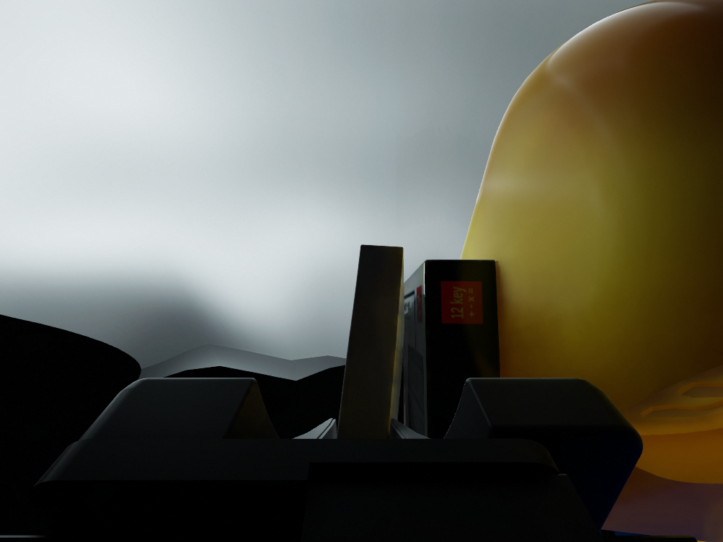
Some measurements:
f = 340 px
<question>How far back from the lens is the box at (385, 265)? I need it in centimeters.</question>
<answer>14.4 cm</answer>
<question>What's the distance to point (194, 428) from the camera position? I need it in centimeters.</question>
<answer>4.3 cm</answer>
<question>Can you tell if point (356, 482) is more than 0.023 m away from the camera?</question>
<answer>yes</answer>
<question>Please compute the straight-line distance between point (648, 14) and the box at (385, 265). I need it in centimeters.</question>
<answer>11.4 cm</answer>
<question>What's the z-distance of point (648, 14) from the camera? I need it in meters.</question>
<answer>0.101 m</answer>
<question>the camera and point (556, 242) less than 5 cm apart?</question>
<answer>no</answer>
